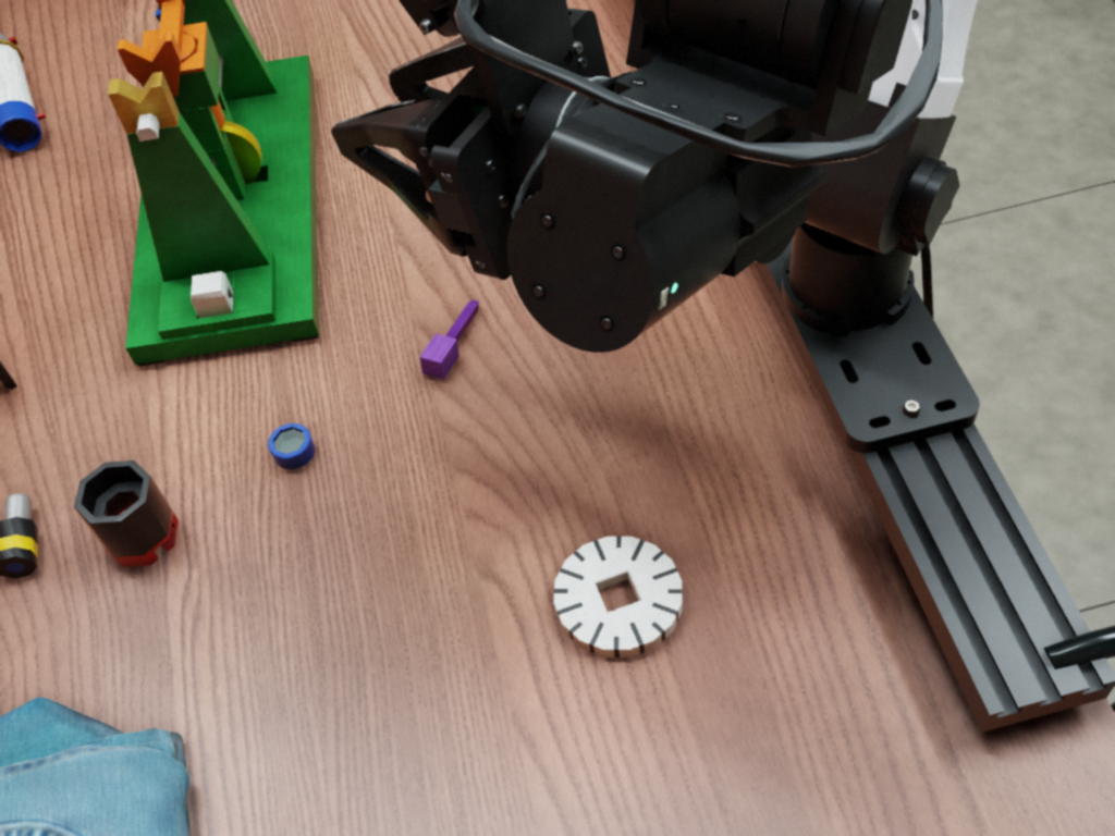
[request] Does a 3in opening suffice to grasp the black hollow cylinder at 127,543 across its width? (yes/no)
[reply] Yes
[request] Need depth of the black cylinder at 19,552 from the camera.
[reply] 26.2in
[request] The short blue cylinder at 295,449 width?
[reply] 0.9in
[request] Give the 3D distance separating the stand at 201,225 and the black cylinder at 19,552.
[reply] 8.2in
